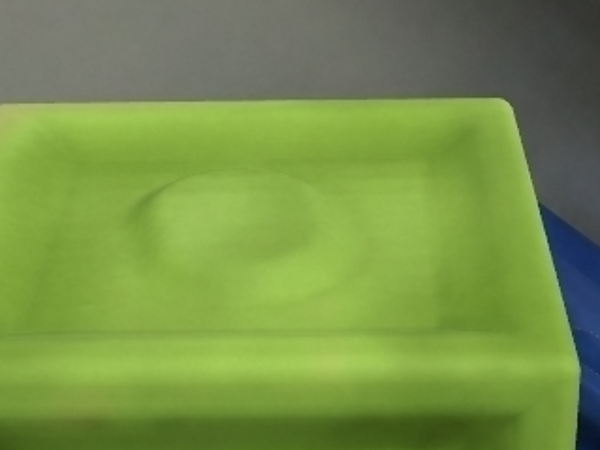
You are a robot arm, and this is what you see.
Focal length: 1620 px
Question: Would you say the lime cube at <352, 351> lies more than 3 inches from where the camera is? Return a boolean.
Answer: True

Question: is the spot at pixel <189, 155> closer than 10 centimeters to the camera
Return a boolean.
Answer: False

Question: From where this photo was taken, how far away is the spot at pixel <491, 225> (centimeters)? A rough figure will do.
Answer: About 14 centimeters

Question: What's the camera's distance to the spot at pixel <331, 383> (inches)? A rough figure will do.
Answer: About 5 inches

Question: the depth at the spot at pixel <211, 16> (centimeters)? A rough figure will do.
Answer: About 25 centimeters

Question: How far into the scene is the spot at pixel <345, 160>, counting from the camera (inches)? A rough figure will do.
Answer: About 6 inches

